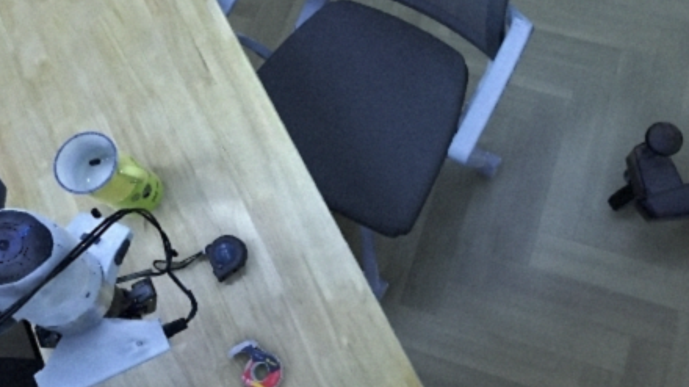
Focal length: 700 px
**Find the distance between the tape measure at pixel x=235, y=257 and the camera. [feet]**
3.8

**Determine the distance from the spot at x=292, y=303 to the yellow cup at pixel x=105, y=187. [feet]**
1.1

**please estimate depth for the tape dispenser at pixel x=274, y=376
[feet]**
3.6

**Please report the distance between the lens and the office chair at pixel x=346, y=124. [feet]**
4.8

